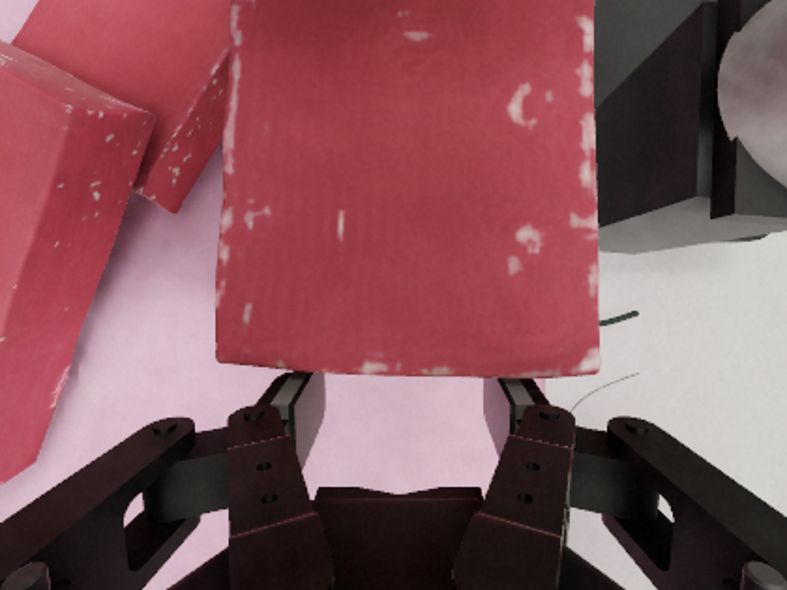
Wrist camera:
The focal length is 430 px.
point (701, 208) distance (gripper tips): 29.9 centimeters
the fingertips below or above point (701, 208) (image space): below
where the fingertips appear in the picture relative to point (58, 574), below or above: above
